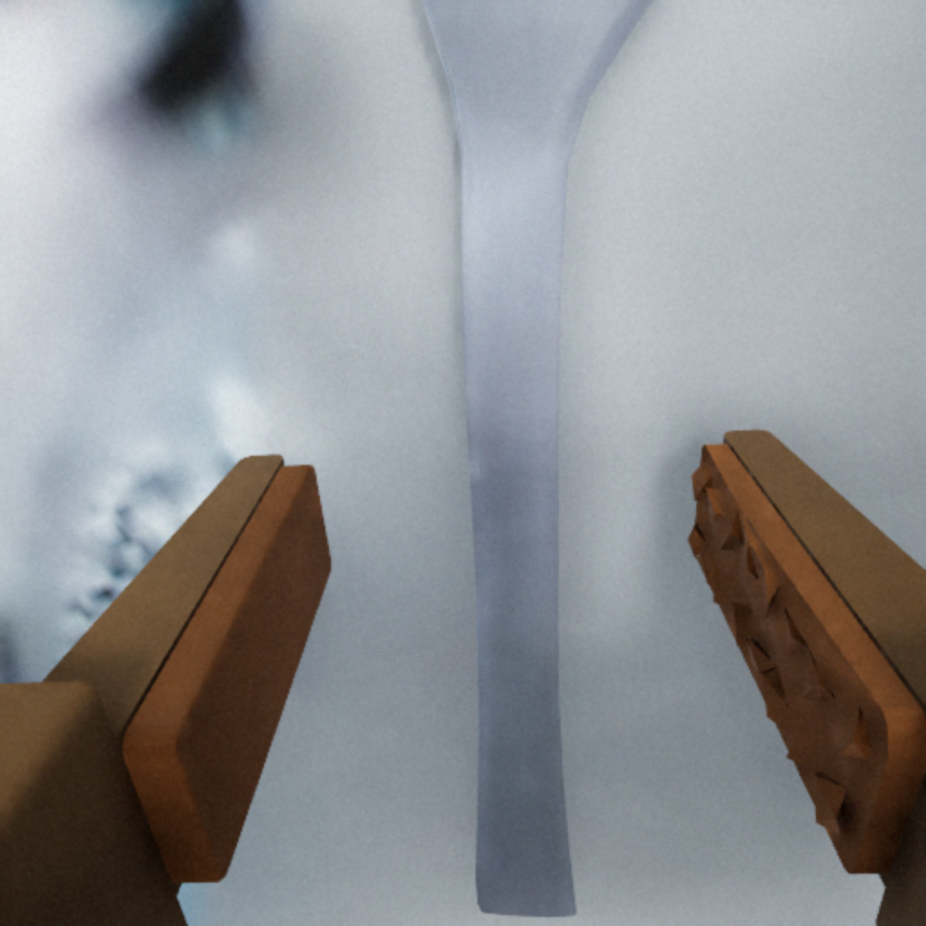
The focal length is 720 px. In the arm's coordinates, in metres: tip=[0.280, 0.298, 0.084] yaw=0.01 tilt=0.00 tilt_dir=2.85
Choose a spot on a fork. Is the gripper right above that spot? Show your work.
Fork: pixel (492, 49)
Spot straight below the gripper: (501, 479)
Gap right in the image ≈ 0.001 m
Gap up in the image ≈ 0.040 m
Image right, in the arm's axes = (cos(yaw), sin(yaw)) = (cos(0.01), sin(0.01)) = (1.000, 0.010)
Image up, in the arm's axes = (-sin(yaw), cos(yaw)) = (-0.010, 1.000)
Move = gap right × image right + gap up × image up = 0.001 × (1.000, 0.010) + 0.040 × (-0.010, 1.000) = (0.001, 0.040) m
New position = tip + move = (0.280, 0.298) + (0.001, 0.040) = (0.281, 0.338) m
Distance to move = √(0.001² + 0.040²) = 0.040 m
Lined up (within 0.02 m)? 0.040 ≥ 0.02, so no
